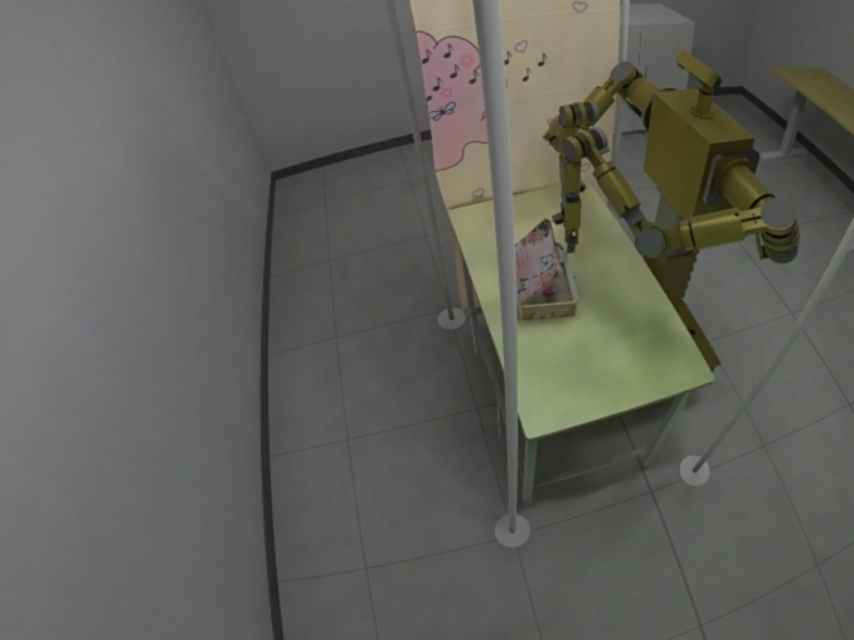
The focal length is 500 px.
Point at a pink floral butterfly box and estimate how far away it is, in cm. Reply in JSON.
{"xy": [549, 258], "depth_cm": 142.3}
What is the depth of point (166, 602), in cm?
108.8
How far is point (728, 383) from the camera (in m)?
2.054
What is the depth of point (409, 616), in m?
1.688
